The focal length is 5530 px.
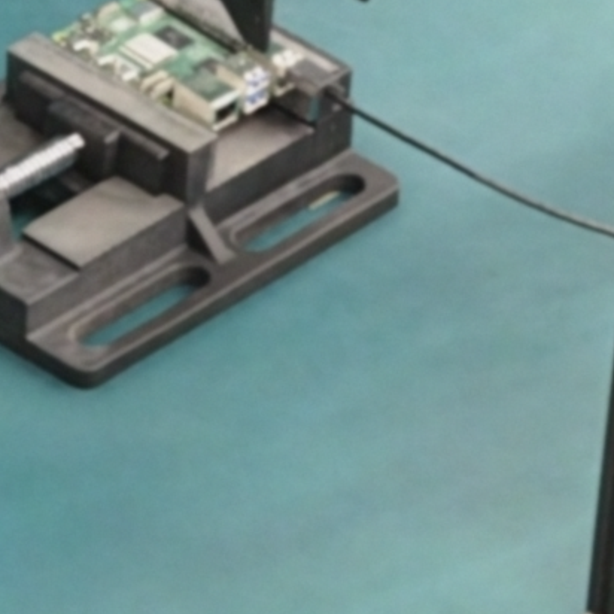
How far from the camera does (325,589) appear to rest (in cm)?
206.2

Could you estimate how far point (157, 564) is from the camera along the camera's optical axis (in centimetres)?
206.8

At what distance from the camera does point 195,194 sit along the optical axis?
220.5 centimetres

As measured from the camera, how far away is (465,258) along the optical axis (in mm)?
2238

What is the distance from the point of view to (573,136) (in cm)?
231.3

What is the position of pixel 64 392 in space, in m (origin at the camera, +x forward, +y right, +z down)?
(2.150, -0.094, 0.033)

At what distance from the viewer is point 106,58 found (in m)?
2.231

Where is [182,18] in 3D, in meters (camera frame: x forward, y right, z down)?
(2.263, -0.051, -0.118)

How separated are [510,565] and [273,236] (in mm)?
224

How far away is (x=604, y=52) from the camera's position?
2365mm

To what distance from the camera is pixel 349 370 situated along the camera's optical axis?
2.172m

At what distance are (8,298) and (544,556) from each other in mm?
239
